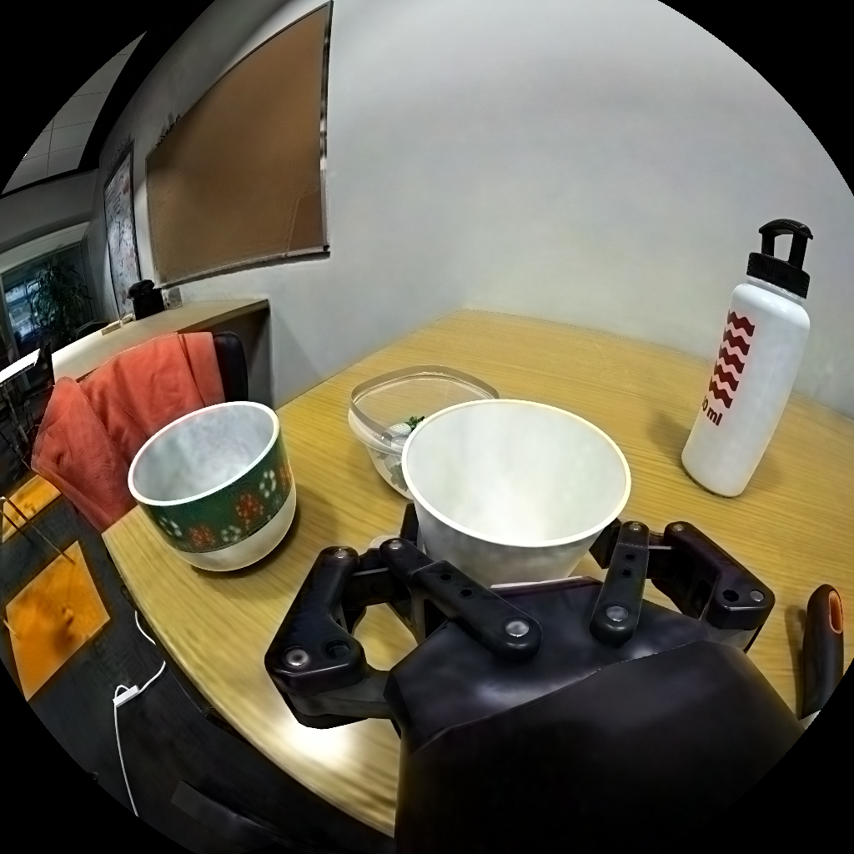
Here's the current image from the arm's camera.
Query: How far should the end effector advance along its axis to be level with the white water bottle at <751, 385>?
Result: 5.4 centimetres forward.
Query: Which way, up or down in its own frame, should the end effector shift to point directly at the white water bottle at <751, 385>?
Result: Up.
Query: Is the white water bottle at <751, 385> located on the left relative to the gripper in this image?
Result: no
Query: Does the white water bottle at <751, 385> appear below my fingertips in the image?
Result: No.
